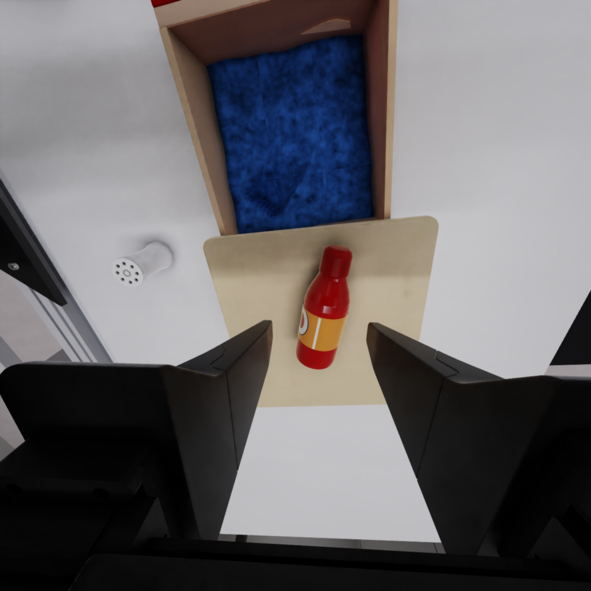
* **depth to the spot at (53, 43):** 183 millimetres
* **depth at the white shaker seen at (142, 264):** 215 millimetres
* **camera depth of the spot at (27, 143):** 217 millimetres
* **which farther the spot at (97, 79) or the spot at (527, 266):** the spot at (527, 266)
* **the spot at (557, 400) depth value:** 35 millimetres
